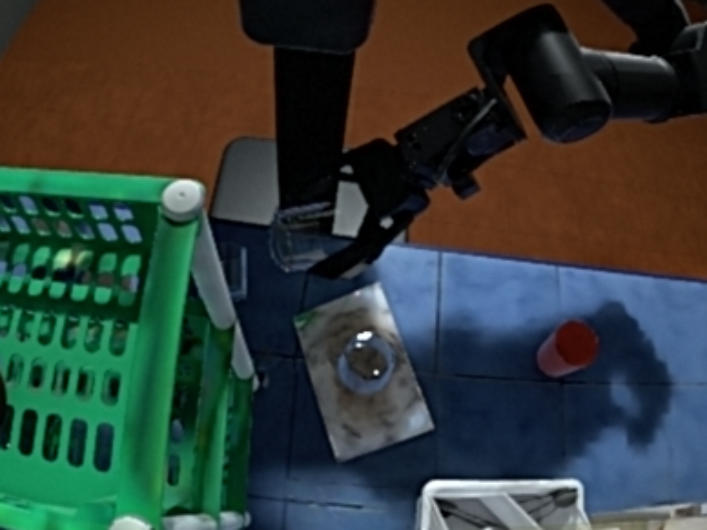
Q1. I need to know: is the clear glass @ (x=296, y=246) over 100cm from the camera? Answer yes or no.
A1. No.

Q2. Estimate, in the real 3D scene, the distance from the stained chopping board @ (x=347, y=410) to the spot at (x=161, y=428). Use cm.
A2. 49.8cm.

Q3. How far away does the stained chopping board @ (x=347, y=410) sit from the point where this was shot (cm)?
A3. 72.9cm.

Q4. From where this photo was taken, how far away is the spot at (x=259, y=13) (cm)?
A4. 61.9cm.

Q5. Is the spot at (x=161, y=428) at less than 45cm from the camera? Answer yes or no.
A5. Yes.

